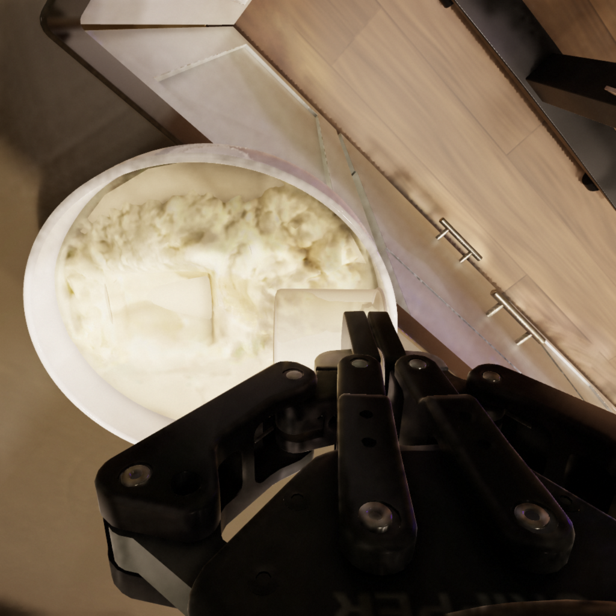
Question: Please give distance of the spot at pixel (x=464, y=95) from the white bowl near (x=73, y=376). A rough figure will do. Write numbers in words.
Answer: One hundred eleven centimetres.

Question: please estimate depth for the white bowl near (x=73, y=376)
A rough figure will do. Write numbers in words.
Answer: Twenty-three centimetres.

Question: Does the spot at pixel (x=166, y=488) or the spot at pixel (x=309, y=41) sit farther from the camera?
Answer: The spot at pixel (x=309, y=41).

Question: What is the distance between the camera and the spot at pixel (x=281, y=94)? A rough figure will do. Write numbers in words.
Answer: Eighty centimetres.

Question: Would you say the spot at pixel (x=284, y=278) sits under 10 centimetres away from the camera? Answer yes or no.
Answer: No.

